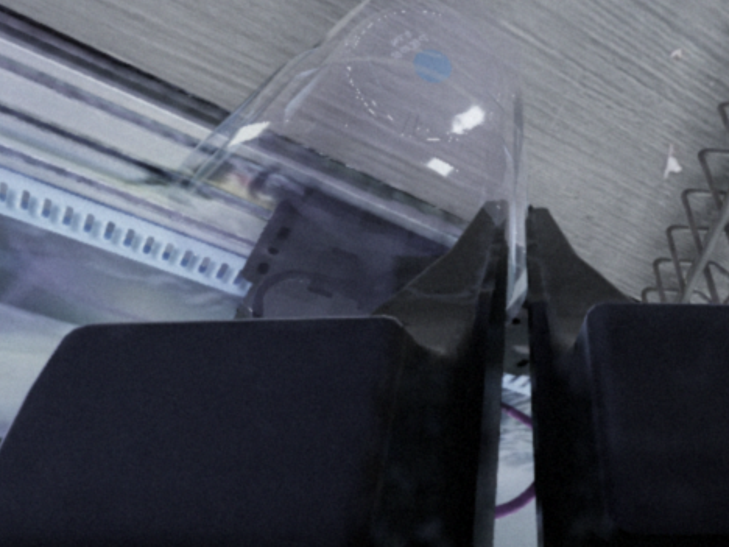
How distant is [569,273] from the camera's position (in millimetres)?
96

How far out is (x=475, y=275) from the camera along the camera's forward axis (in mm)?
98

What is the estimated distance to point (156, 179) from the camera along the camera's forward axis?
366mm

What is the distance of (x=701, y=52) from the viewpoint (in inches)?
8.94

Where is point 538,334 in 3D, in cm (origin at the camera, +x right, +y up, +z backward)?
(2.6, -0.9, -8.4)

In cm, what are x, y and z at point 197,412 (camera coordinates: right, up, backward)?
(-0.8, -0.7, -3.9)

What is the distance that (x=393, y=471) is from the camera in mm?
39

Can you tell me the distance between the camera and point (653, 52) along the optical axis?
0.233 meters

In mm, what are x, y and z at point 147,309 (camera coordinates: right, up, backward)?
(-135, -16, -468)

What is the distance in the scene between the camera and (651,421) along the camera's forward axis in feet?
0.107

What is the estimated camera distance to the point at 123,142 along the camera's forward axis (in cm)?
34.8

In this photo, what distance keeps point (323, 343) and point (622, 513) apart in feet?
0.064

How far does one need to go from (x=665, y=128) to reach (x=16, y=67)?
1.071 ft

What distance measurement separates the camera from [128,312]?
474 mm
